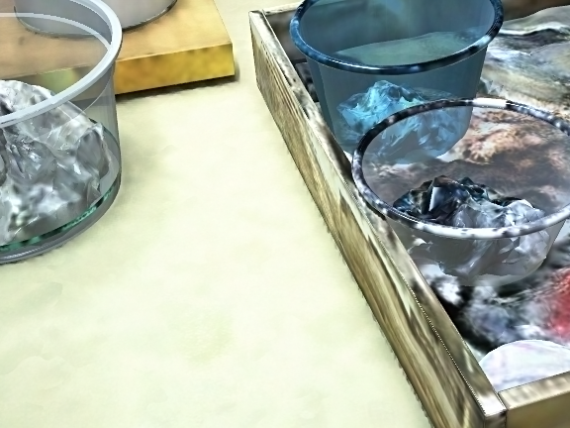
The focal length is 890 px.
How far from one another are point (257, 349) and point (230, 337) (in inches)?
0.45

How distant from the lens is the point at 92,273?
0.335 m

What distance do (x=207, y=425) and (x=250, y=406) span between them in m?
0.015

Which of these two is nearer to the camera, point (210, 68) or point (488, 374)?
point (488, 374)

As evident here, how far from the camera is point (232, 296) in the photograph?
0.322 metres

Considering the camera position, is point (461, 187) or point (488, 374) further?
point (461, 187)

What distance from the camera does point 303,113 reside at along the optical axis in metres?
0.338

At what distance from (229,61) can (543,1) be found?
6.24 inches

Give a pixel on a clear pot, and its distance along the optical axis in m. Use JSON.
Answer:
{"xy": [412, 171], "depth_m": 0.333}

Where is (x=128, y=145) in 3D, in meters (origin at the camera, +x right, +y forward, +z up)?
(-0.070, 0.399, 0.031)

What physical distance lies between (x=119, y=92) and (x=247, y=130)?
6.8 centimetres

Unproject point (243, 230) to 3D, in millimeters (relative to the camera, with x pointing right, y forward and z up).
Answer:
(-16, 350, -6)

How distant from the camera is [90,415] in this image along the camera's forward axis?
284mm

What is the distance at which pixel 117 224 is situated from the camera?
14.04 inches

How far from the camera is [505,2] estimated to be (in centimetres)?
43.3

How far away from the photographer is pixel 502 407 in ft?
0.738

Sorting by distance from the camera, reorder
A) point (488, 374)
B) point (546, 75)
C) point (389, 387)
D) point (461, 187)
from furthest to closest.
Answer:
point (546, 75), point (461, 187), point (389, 387), point (488, 374)

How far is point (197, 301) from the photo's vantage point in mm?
321
